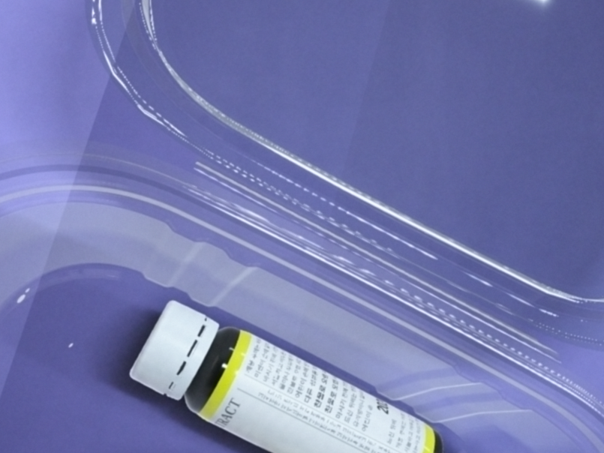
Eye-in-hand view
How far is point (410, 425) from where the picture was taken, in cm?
Roughly 20.6 cm.

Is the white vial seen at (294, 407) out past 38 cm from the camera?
no

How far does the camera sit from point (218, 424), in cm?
20.0 cm.

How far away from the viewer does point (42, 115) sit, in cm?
That's 21.9 cm.

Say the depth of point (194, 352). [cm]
I'd estimate 19.5 cm.

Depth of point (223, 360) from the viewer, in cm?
Close to 19.6 cm.

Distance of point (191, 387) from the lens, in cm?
Its depth is about 19.8 cm.

